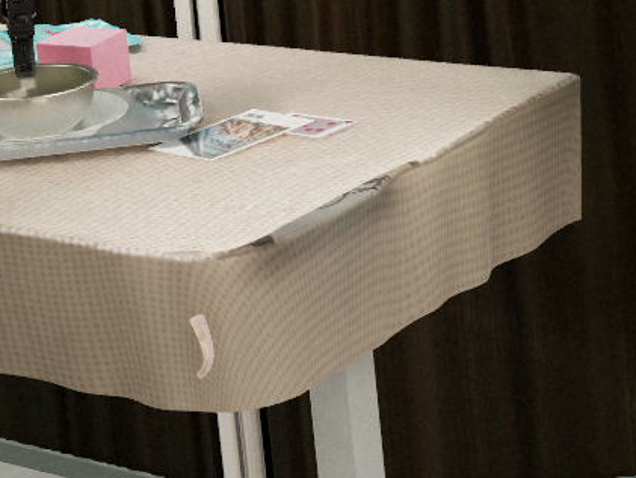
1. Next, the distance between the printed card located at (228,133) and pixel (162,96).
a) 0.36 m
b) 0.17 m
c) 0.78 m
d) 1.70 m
b
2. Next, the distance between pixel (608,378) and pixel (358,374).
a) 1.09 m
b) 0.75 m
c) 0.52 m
b
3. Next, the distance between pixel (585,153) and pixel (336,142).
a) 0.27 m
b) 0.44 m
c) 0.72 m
c
